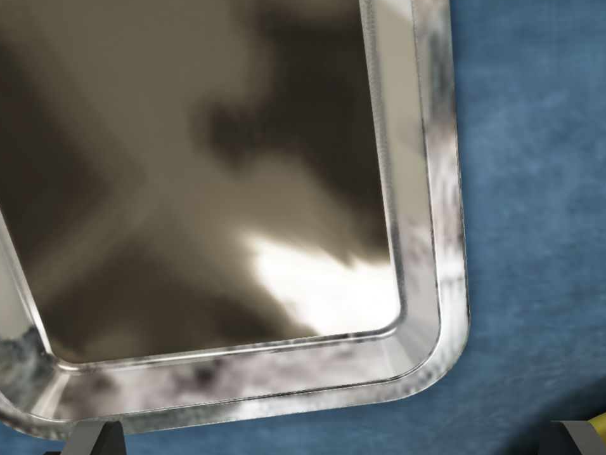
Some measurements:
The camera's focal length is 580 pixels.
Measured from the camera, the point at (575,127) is 7.5 in away.
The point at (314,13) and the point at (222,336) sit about 4.7 in from each other.
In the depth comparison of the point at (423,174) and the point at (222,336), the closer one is the point at (423,174).
